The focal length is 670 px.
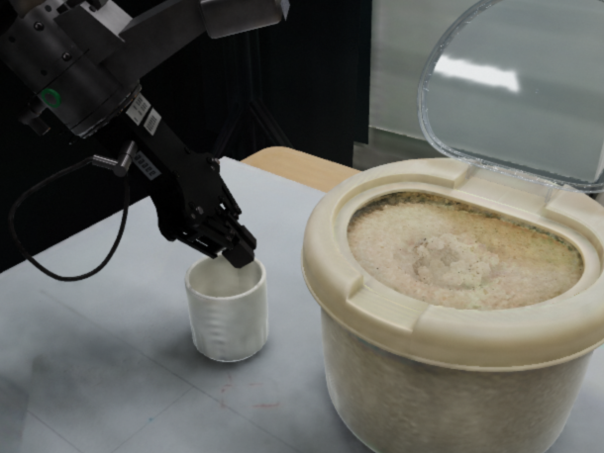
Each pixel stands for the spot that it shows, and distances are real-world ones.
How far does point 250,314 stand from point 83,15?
23.9 centimetres

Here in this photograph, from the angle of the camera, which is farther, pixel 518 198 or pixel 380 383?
pixel 518 198

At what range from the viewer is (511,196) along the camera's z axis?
1.501ft

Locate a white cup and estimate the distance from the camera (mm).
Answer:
[238, 300], 496 mm

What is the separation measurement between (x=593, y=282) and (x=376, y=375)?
13.3cm

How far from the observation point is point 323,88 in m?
1.69

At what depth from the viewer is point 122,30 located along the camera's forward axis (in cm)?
41.6

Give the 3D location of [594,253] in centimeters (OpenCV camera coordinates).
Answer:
(17.4, 1.6, 39.8)

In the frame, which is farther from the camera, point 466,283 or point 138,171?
point 138,171

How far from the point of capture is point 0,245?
1637 mm

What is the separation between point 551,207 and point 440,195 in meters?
0.07

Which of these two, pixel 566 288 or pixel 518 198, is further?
pixel 518 198

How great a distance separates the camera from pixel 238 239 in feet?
1.64

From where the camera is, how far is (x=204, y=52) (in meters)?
1.92

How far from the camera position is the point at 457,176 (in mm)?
469

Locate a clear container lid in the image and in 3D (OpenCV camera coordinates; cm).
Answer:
(520, 140), at (14.7, -5.8, 44.9)

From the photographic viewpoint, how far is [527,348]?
0.34 m

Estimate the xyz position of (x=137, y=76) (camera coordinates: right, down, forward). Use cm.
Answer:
(-10.4, -9.5, 42.4)

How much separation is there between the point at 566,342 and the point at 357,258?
0.13 meters
